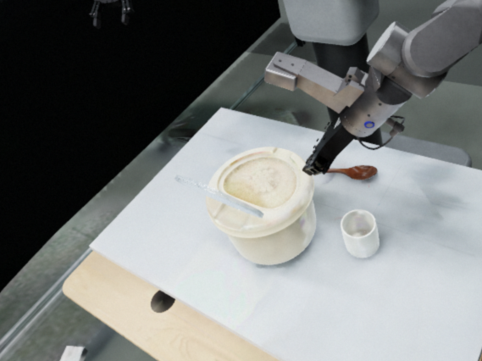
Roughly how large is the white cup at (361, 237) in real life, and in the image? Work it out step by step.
Physical span ≈ 8.7 cm
Opposite edges: (354, 210), (366, 257)
Span in pixels = √((366 - 354)² + (257 - 210)²) = 49 px
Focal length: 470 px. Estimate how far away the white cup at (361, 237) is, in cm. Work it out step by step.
Depth = focal length · physical span / span in pixels = 470 · 8.7 / 49 = 83.4 cm
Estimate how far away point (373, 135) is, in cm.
125.3
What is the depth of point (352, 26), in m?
0.989
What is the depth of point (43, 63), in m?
1.812
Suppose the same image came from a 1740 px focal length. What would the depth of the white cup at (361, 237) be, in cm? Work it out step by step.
Depth = focal length · physical span / span in pixels = 1740 · 8.7 / 49 = 308.9 cm
